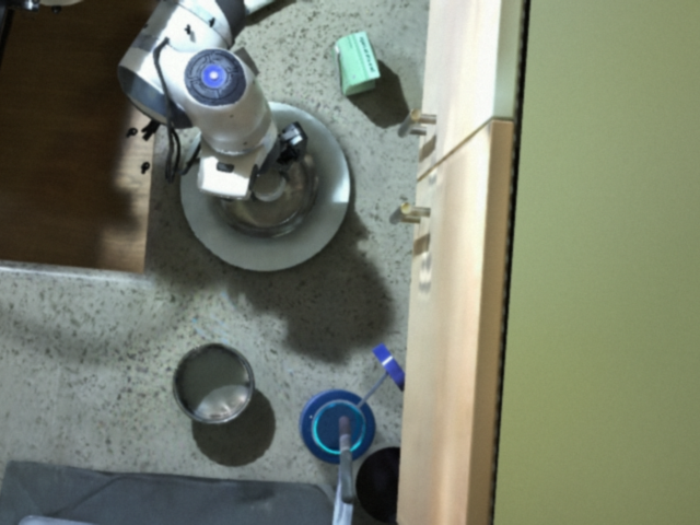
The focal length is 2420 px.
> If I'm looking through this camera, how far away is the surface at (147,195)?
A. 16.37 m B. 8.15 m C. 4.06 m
C
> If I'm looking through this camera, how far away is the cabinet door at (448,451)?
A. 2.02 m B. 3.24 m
A
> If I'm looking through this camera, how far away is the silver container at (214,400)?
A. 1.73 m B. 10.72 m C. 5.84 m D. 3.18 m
D
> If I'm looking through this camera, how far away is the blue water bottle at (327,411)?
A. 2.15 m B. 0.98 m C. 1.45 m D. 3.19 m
D
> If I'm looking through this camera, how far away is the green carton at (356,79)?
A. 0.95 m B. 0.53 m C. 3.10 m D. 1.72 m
C
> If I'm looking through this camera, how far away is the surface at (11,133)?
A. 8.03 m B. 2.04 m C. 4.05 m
C
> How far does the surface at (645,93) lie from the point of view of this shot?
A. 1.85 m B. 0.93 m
A
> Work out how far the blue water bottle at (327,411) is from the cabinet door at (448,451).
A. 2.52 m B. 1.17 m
B
